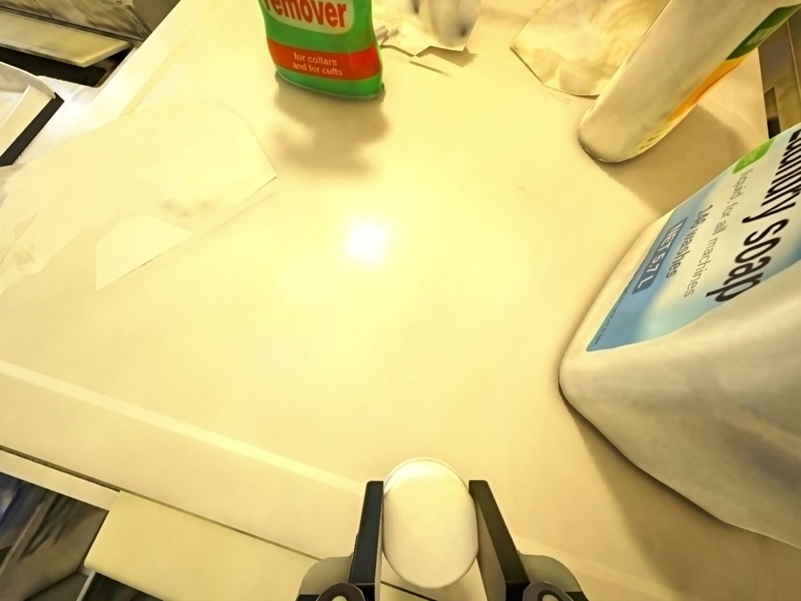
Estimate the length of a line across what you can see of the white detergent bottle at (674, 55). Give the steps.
True size ~ 7.0 cm
Opposite edges: (648, 28), (709, 91)
Apparent size = sqrt((709 - 648)**2 + (91 - 28)**2) = 88 px
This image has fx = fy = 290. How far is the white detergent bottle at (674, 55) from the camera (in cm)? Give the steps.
Distance = focal length * true size / apparent size = 290 * 7.0 / 88 = 23.1 cm
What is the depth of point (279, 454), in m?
0.204
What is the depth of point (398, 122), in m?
0.302
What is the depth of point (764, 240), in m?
0.134
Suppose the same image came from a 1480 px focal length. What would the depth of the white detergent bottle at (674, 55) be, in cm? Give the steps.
Distance = focal length * true size / apparent size = 1480 * 7.0 / 88 = 117.7 cm
